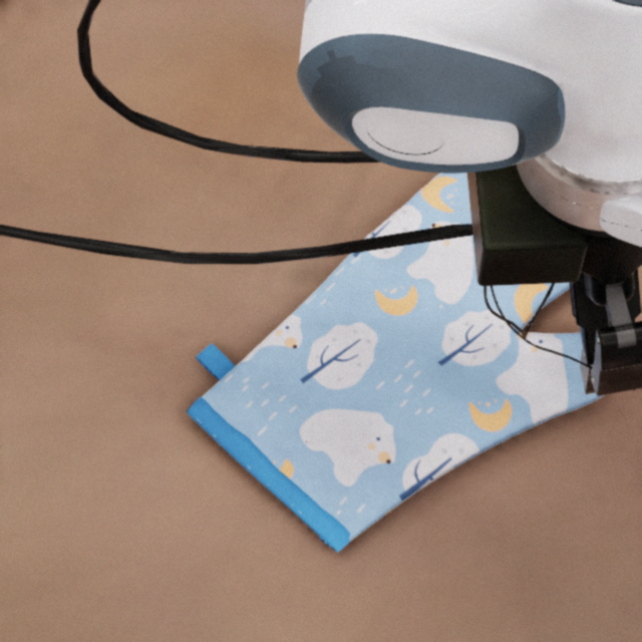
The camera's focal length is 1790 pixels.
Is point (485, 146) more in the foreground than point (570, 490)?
Yes
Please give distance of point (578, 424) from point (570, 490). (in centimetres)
4.2 centimeters
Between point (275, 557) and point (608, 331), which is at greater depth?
Point (275, 557)
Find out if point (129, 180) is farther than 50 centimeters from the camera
Yes
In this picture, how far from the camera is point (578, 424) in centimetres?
107.0 centimeters
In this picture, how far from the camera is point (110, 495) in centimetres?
107.5 centimeters
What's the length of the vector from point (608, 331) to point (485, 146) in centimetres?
17.9 centimeters
